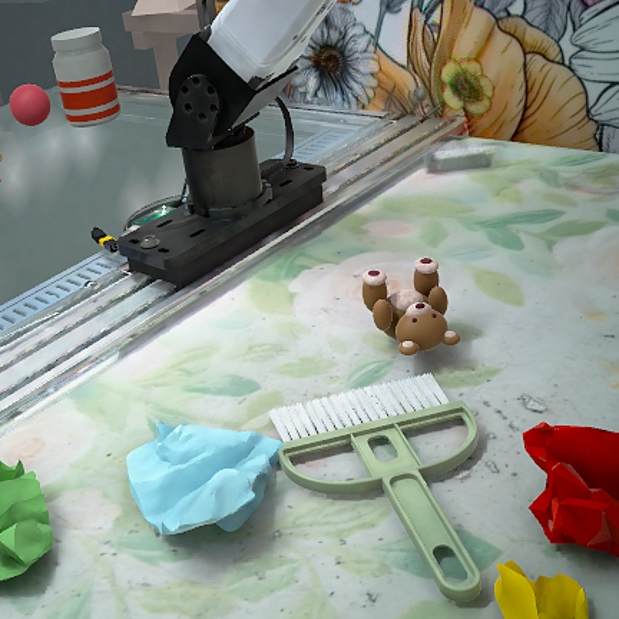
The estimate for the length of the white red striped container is 12 cm.
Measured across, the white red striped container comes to 7 cm.
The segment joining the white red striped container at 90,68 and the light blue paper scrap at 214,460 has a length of 72 cm.
